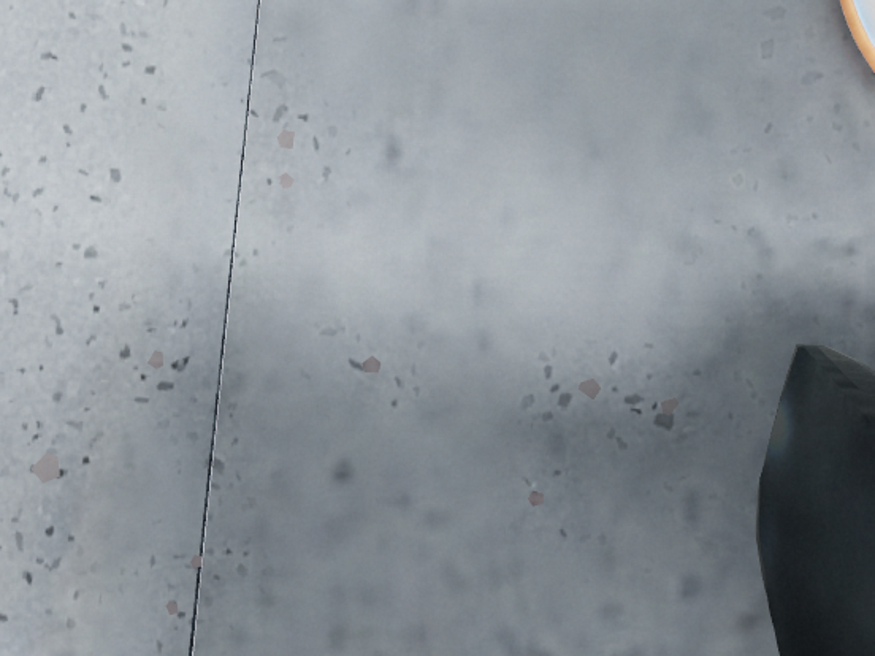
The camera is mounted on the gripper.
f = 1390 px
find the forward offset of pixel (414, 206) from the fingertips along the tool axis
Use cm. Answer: 6.6 centimetres
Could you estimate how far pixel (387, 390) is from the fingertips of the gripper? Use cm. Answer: 6.0 centimetres
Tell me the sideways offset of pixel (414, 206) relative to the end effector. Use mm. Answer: 12 millimetres right
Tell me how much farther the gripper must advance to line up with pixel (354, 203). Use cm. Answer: 6.6 centimetres
